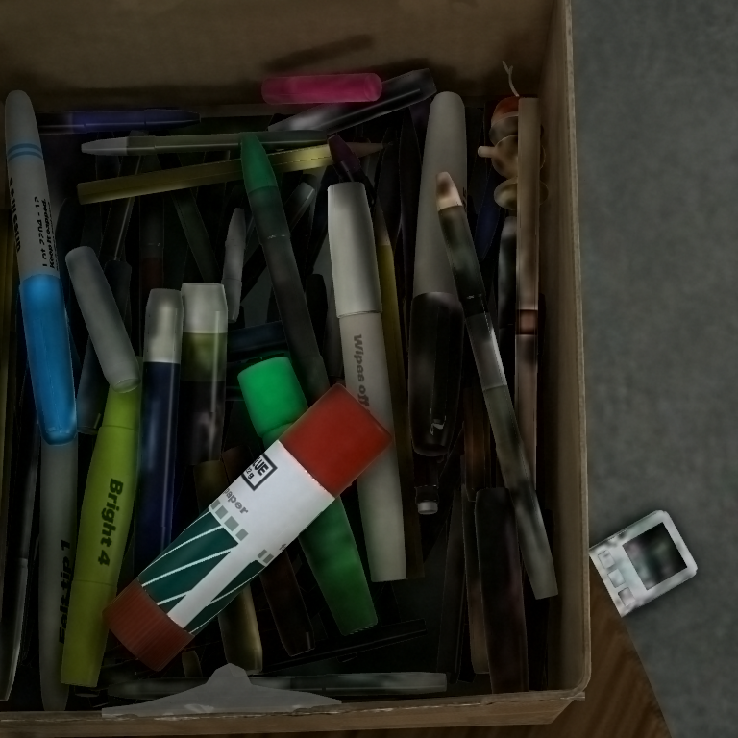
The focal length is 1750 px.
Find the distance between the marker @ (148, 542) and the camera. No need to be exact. The estimated depth of the marker @ (148, 542) from the camera is 56 centimeters.
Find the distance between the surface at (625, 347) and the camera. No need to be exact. The estimated depth of the surface at (625, 347) from the camera is 112 centimeters.
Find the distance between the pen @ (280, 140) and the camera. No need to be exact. The estimated depth of the pen @ (280, 140) from the camera is 61 centimeters.
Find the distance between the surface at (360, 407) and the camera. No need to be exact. The estimated depth of the surface at (360, 407) from the camera is 54 centimeters.
